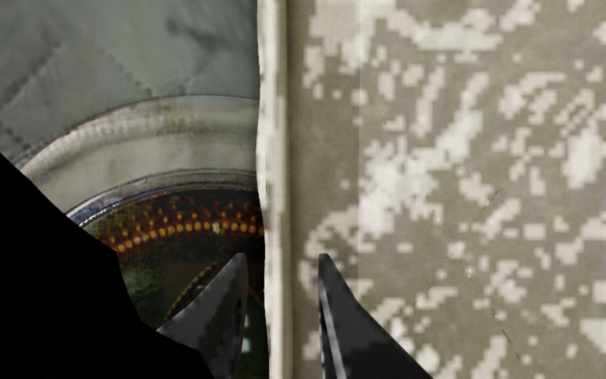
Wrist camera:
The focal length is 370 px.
In camera coordinates, the spot at pixel [513, 149] has a depth of 5.7 inches.
From the spot at pixel [484, 277] to the spot at pixel [518, 368] it is 1.7 inches.
In this image, the depth of the spot at pixel [497, 15] is roughly 5.5 inches.
The spot at pixel [534, 247] has a depth from the camera of 5.9 inches.
The spot at pixel [286, 147] and the spot at pixel [534, 247] sit about 4.3 inches from each other.
From the viewpoint of this photo, the spot at pixel [484, 277] is 6.0 inches away.
The direct distance between the spot at pixel [513, 149] and the spot at pixel [524, 331] works out to 3.0 inches.
